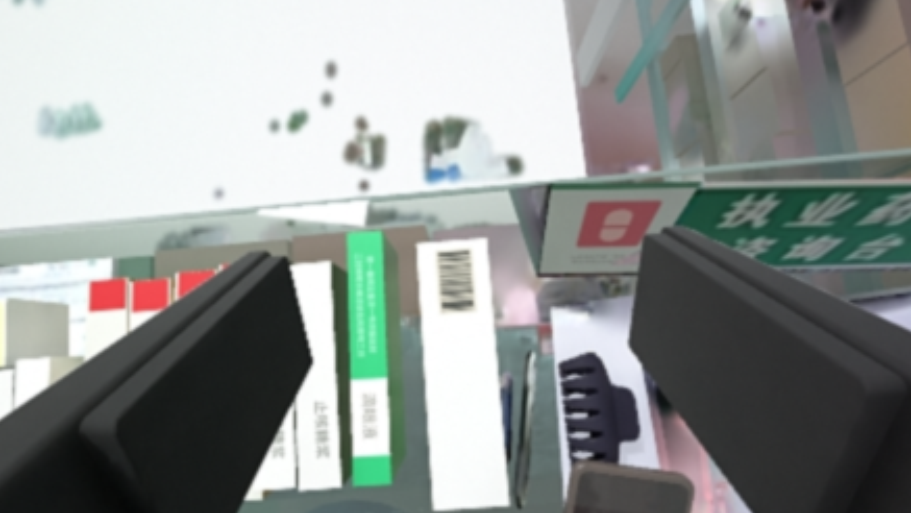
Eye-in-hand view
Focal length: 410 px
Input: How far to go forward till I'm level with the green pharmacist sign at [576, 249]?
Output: Along the tool axis, the green pharmacist sign at [576, 249] sits beyond the tool tip by 19.3 cm.
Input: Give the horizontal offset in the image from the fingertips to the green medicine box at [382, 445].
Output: The left-right offset of the green medicine box at [382, 445] with respect to the end effector is 4.1 cm to the left.
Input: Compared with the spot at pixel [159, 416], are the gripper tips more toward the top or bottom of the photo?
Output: The gripper tips are nearer the top of the photo than the spot at pixel [159, 416].
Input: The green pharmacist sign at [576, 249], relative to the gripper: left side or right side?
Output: With the gripper as reference, the green pharmacist sign at [576, 249] sits to the right.
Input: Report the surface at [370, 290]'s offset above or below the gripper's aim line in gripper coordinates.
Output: In the gripper frame, the vertical correction needed to align with the surface at [370, 290] is 7.1 cm down.
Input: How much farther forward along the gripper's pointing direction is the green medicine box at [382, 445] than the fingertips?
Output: Ignoring sideways offset, the green medicine box at [382, 445] is ahead of the fingertips along the gripper's axis by 11.0 cm.
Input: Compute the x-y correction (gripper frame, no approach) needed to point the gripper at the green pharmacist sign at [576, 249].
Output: To line the gripper up with the green pharmacist sign at [576, 249] in its own frame, it should move 8.3 cm to the right and 5.7 cm down.
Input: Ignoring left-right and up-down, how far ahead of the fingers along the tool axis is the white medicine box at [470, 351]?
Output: To be level with the white medicine box at [470, 351], the gripper must still advance 10.7 cm.
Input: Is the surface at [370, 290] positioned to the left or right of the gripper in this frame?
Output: Aligning the TCP with the surface at [370, 290] requires a shift to the left.
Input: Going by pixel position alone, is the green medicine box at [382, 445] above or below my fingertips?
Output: The green medicine box at [382, 445] appears below the fingertips in the image.
